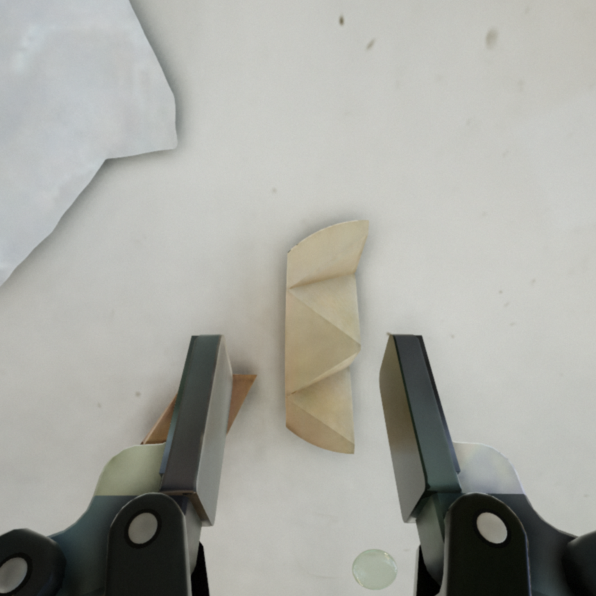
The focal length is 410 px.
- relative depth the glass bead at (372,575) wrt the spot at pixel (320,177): 3.7 cm
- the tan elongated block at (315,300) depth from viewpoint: 12.0 cm
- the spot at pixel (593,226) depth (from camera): 13.3 cm
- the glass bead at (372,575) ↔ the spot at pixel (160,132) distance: 18.3 cm
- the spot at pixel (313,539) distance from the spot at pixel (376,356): 8.7 cm
